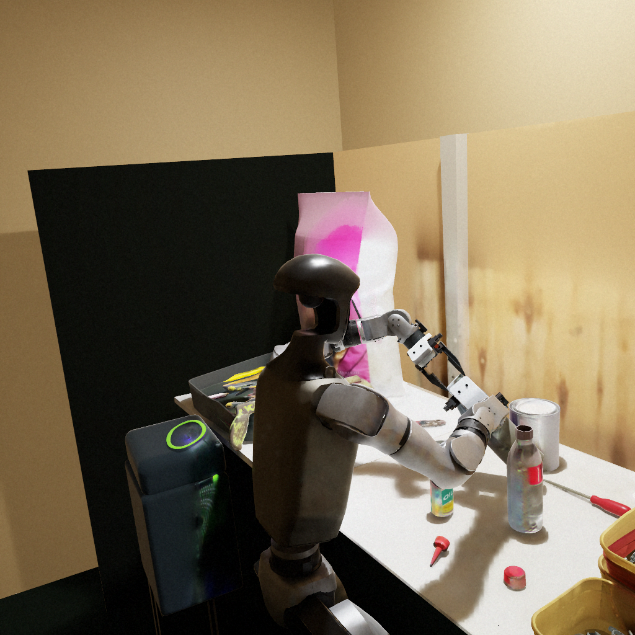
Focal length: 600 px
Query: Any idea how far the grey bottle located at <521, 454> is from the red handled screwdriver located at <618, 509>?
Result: 23.4 centimetres
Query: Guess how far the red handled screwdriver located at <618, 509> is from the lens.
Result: 113.4 centimetres
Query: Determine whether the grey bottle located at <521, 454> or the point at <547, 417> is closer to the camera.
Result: the grey bottle located at <521, 454>
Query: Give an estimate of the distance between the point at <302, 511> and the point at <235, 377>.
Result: 92.6 centimetres
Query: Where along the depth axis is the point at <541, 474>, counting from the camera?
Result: 109.5 centimetres
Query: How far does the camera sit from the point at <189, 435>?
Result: 161.6 centimetres
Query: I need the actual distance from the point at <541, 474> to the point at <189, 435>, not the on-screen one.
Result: 91.2 centimetres
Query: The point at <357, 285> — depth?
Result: 99.8 centimetres
